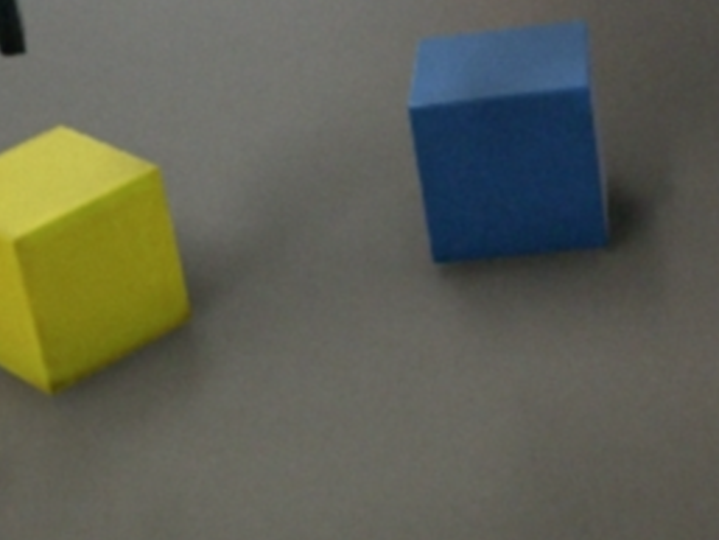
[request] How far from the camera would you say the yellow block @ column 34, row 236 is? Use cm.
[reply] 54.7
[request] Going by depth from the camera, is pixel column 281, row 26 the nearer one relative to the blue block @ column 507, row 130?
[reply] no
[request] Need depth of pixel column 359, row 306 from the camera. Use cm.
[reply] 58.1
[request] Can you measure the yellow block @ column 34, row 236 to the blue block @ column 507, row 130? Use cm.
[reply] 13.0
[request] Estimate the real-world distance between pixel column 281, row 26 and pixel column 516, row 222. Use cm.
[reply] 21.8
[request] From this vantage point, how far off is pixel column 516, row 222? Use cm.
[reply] 58.3
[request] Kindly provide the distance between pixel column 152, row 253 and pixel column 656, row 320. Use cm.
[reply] 13.6
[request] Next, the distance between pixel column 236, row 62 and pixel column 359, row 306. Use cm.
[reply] 19.3
